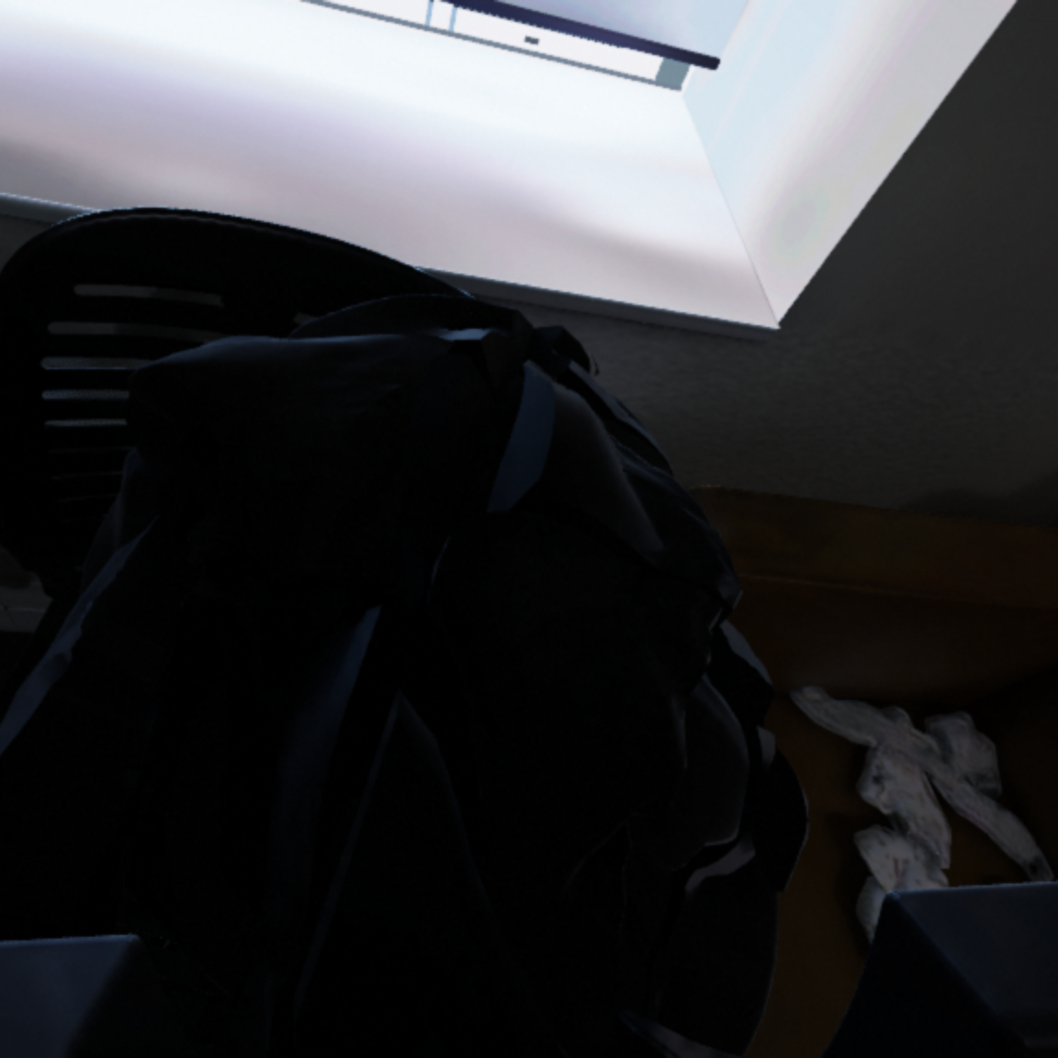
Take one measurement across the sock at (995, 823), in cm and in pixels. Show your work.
True size: about 14.7 cm
Opposite edges: (956, 788), (1054, 876)
Size in pixels = sqrt((1054 - 956)^2 + (876 - 788)^2) = 132 px
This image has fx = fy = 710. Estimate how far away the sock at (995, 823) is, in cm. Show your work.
Distance = focal length * true size / size in pixels = 710 * 14.7 / 132 = 79.1 cm
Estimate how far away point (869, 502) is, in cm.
103.3
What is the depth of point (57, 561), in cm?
64.5
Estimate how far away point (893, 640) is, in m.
0.758
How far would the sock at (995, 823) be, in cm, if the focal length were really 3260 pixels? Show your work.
Distance = focal length * true size / size in pixels = 3260 * 14.7 / 132 = 363.0 cm
